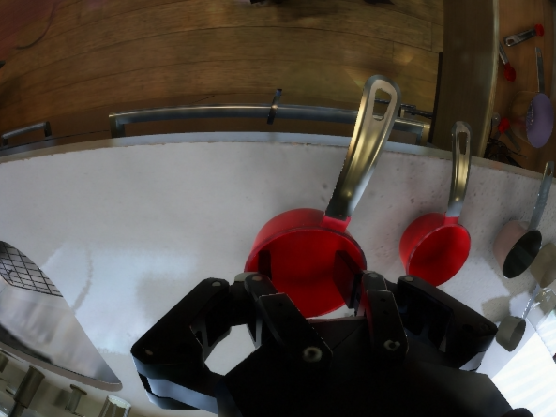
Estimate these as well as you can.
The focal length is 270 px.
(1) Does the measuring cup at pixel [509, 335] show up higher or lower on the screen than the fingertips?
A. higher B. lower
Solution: B
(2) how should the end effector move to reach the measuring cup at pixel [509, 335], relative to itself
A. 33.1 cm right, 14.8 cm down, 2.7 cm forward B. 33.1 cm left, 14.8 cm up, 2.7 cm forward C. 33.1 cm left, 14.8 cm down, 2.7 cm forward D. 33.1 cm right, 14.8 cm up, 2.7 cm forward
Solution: A
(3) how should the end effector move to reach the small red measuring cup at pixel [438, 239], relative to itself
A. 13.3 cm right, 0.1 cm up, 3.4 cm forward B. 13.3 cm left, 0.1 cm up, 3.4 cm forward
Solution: A
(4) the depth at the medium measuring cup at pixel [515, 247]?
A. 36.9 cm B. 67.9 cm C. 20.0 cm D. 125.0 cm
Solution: C
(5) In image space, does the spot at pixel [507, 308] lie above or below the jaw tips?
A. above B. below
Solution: B
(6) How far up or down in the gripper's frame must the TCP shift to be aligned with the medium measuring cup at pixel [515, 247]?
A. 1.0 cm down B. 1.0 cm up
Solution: A
